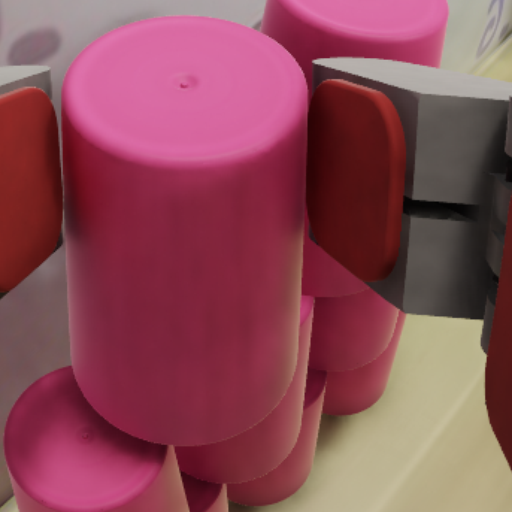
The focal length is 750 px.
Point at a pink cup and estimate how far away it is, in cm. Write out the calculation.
Position in the image: (220, 300)
Endpoints: (64, 230), (304, 230)
Span in pixels = 304 - 64 = 240 px
Actual span ≈ 4.6 cm
Depth = focal length * actual span / span in pixels = 750 * 4.6 / 240 = 14.4 cm
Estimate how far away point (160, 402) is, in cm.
16.3
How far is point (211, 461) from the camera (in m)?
0.26
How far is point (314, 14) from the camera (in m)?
0.16
